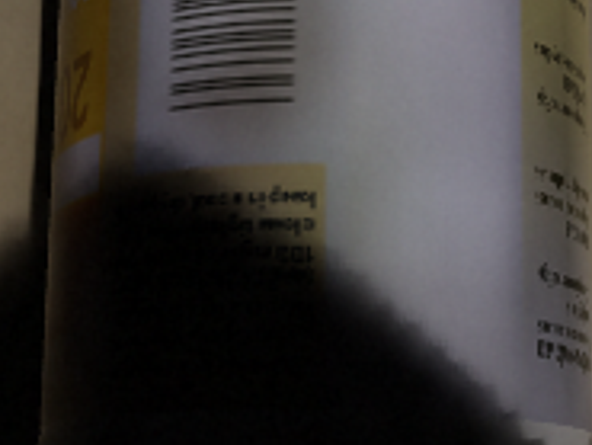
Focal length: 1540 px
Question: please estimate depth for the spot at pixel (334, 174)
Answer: 5.3 inches

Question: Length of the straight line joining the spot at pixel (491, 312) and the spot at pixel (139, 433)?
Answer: 1.3 inches

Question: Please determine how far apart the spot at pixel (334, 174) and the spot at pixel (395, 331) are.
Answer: 0.6 inches

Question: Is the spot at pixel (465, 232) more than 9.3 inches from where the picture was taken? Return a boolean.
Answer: False

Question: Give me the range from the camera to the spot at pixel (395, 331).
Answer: 5.2 inches

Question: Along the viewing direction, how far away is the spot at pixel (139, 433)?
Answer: 5.3 inches

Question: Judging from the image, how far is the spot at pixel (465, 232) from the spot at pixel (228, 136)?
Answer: 0.9 inches

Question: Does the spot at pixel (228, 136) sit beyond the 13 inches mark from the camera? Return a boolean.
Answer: False

